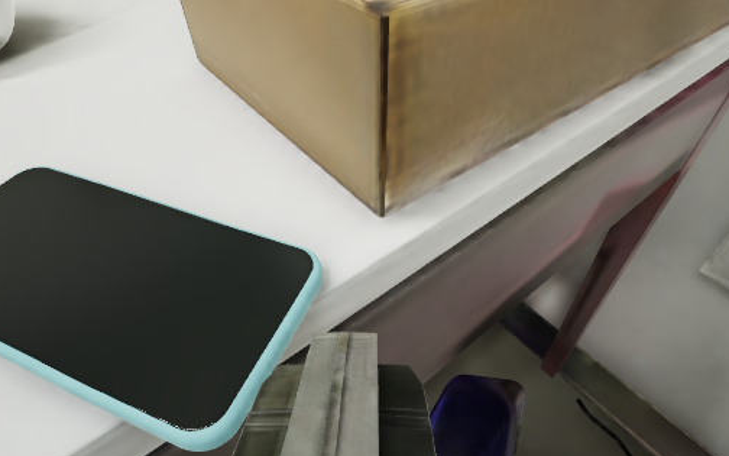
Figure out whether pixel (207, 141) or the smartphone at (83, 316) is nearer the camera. the smartphone at (83, 316)
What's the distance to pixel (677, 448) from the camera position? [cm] 73.6 centimetres
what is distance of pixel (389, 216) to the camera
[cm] 17.7 centimetres
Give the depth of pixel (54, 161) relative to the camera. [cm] 20.7 centimetres
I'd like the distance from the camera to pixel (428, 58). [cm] 13.7 centimetres
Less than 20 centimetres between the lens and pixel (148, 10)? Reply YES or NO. NO
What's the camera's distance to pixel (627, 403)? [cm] 78.5 centimetres
